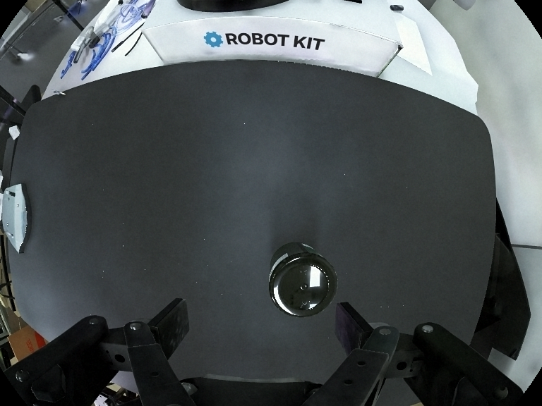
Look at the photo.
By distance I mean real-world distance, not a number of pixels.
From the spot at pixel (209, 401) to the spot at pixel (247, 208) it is 26.9 centimetres.
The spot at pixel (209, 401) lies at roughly 3.8 centimetres from the camera.
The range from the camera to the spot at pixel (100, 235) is 30.3 centimetres.
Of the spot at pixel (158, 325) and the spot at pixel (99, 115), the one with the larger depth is the spot at pixel (99, 115).
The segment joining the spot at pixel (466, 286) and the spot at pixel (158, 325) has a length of 50.3 centimetres.
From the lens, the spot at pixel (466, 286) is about 29.0 centimetres away.
